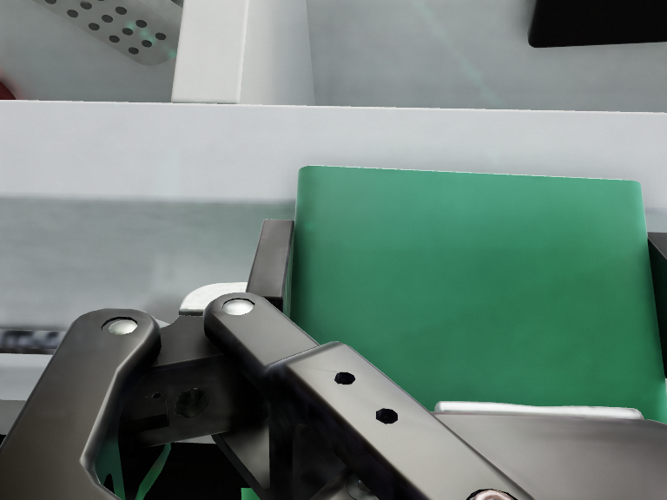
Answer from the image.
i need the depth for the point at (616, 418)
99 millimetres

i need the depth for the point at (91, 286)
265 millimetres

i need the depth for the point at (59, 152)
191 millimetres

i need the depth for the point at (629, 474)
89 millimetres

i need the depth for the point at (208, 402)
117 millimetres

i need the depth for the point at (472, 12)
414 millimetres

